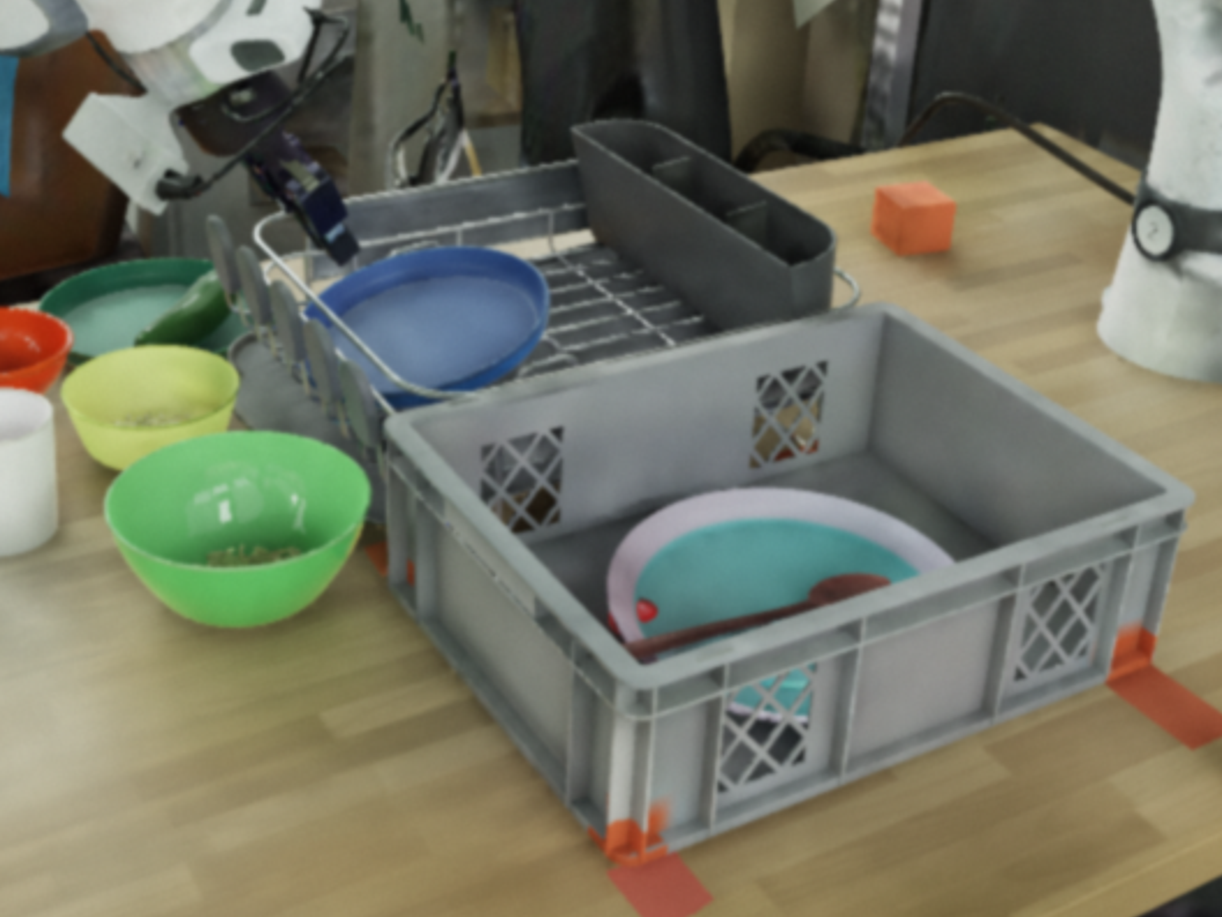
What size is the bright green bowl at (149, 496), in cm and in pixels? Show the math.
Physical size ≈ 15.4 cm
Edge pixels: (111, 529), (361, 529)
Size in pixels = 361 - 111 = 250 px
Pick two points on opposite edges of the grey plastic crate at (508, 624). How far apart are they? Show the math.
Physical size ≈ 44.8 cm
Edge pixels: (442, 656), (1182, 484)
Size in pixels = √((1182 - 442)² + (656 - 484)²) = 760 px
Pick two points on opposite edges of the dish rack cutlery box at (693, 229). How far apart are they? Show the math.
Physical size ≈ 11.0 cm
Edge pixels: (661, 284), (731, 166)
Size in pixels = √((731 - 661)² + (284 - 166)²) = 137 px
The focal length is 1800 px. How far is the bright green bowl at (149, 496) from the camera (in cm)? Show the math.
Depth = focal length · physical size / size in pixels = 1800 · 15.4 / 250 = 110.9 cm
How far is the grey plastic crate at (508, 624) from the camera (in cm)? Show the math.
Depth = focal length · physical size / size in pixels = 1800 · 44.8 / 760 = 106.1 cm
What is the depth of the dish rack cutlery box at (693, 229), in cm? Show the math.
Depth = focal length · physical size / size in pixels = 1800 · 11.0 / 137 = 144.5 cm
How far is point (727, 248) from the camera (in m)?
1.29
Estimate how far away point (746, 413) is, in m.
1.22
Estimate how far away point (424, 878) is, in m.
0.91
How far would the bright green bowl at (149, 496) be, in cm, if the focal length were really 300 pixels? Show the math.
Depth = focal length · physical size / size in pixels = 300 · 15.4 / 250 = 18.5 cm
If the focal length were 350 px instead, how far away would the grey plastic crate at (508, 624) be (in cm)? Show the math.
Depth = focal length · physical size / size in pixels = 350 · 44.8 / 760 = 20.6 cm
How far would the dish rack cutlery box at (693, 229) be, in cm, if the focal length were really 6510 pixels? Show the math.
Depth = focal length · physical size / size in pixels = 6510 · 11.0 / 137 = 522.7 cm
